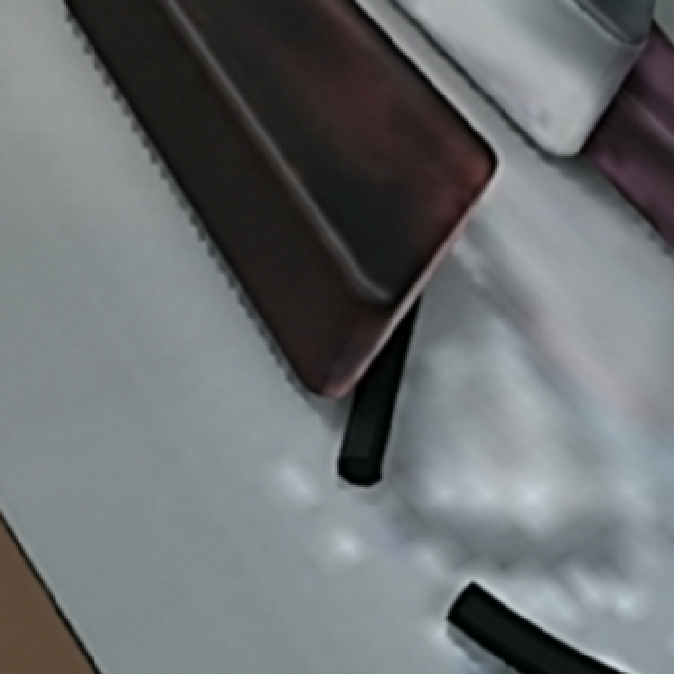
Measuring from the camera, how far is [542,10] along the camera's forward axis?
225mm

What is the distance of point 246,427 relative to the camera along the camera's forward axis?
0.18m

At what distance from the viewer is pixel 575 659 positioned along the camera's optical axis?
0.17 m

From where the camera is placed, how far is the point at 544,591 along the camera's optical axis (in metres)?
0.18

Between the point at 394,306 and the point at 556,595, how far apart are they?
38 millimetres

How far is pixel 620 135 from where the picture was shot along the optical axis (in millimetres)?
229

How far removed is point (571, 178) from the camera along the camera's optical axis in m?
0.23

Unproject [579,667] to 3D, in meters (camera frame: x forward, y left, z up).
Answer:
(0.167, -0.025, -0.034)

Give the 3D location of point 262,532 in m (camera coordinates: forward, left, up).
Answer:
(0.174, 0.008, -0.021)

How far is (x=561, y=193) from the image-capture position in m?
0.23

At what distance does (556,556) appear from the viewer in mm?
186

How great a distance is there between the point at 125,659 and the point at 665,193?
0.11 m
